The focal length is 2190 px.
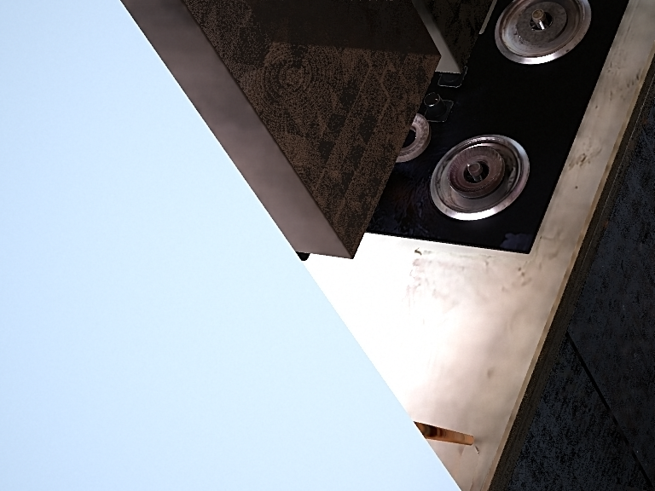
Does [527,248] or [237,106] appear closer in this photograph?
[237,106]

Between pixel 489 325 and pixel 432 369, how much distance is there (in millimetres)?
141

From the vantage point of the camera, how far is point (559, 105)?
14.891 feet

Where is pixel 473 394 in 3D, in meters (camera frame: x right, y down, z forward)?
(0.282, 0.287, 4.224)

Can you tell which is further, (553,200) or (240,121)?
(553,200)

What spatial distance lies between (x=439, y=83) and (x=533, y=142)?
295 mm

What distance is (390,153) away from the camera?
362.1 cm

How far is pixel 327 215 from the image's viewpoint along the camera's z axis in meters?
3.596

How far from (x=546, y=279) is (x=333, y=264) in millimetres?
475

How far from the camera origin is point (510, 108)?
15.040 feet

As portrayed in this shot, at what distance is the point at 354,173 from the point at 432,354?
782 mm

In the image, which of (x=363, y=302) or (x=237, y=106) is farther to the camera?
(x=363, y=302)

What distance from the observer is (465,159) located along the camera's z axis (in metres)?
4.525

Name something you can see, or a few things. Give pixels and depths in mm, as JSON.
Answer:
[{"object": "black control knob", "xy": [439, 109], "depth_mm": 4628}]

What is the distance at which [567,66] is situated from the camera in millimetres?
4591

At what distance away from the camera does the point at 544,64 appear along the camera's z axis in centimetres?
461.8

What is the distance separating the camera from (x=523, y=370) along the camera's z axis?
4212mm

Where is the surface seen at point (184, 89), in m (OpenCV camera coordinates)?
(-0.212, -0.232, 3.242)
